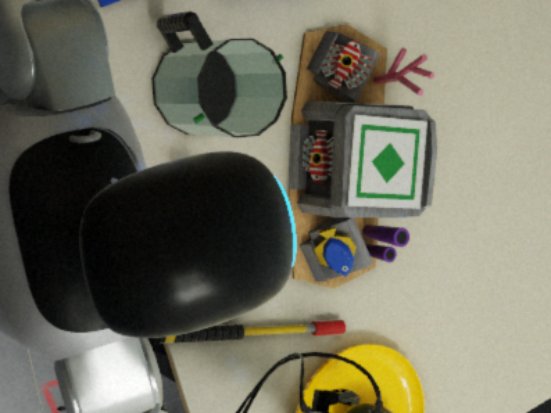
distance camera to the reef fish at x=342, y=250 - 126 cm
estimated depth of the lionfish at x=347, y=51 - 125 cm
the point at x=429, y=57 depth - 135 cm
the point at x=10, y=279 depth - 81 cm
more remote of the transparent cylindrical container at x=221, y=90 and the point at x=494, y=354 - the point at x=494, y=354
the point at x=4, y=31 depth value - 78 cm
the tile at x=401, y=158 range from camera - 121 cm
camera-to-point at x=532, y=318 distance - 149 cm
